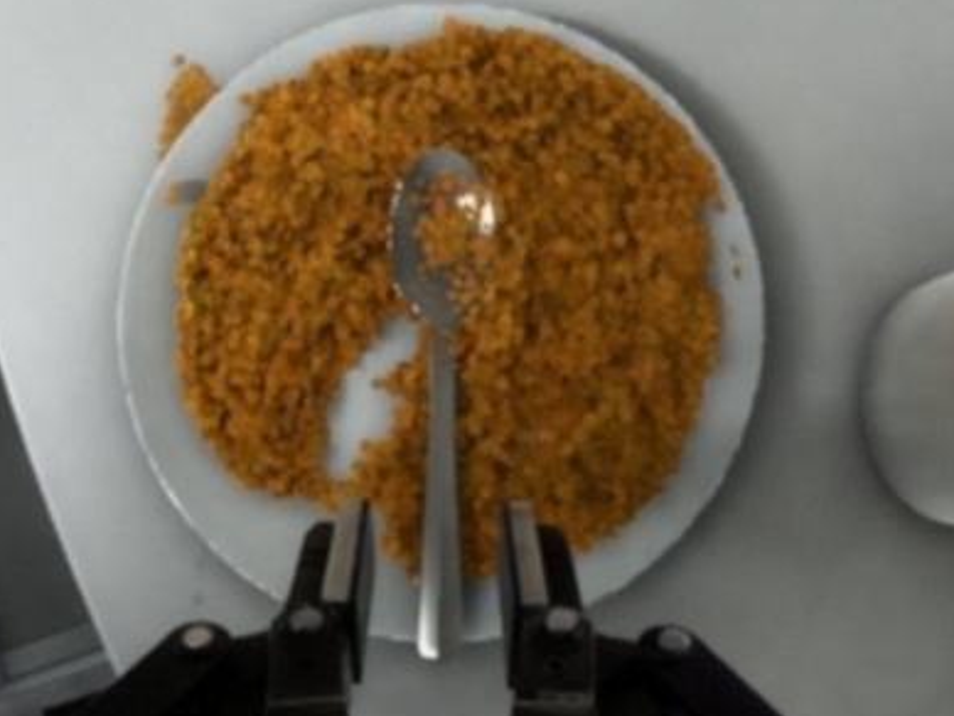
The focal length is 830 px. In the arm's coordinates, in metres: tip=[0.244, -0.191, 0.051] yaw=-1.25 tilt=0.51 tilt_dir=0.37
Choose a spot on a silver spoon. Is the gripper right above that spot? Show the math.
Silver spoon: at (443, 621)
Where the gripper would land: (442, 517)
Gap right in the image ≈ 0.001 m
Gap up in the image ≈ -0.029 m
Image right, in the arm's axes = (cos(yaw), sin(yaw)) = (cos(-1.25), sin(-1.25)) = (0.315, -0.949)
Image up, in the arm's axes = (-sin(yaw), cos(yaw)) = (0.949, 0.315)
Move = gap right · image right + gap up · image up = 0.001 · (0.315, -0.949) + (-0.029) · (0.949, 0.315) = (-0.027, -0.010) m
Goal = tip + move = (0.244, -0.191) + (-0.027, -0.010) = (0.217, -0.201) m
Distance to move = √((-0.027)² + (-0.010)²) = 0.029 m
Lined up (within 0.02 m)? 0.029 ≥ 0.02, so no
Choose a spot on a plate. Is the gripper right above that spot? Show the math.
Plate: at (328, 367)
Where the gripper would land: (442, 517)
Gap right in the image ≈ -0.034 m
Gap up in the image ≈ 0.042 m
Image right, in the arm's axes = (cos(yaw), sin(yaw)) = (cos(-1.25), sin(-1.25)) = (0.315, -0.949)
Image up, in the arm's axes = (-sin(yaw), cos(yaw)) = (0.949, 0.315)
Move = gap right · image right + gap up · image up = -0.034 · (0.315, -0.949) + 0.042 · (0.949, 0.315) = (0.029, 0.045) m
Goal = tip + move = (0.244, -0.191) + (0.029, 0.045) = (0.273, -0.146) m
Distance to move = √(0.029² + 0.045²) = 0.054 m
Lined up (within 0.02 m)? 0.054 ≥ 0.02, so no
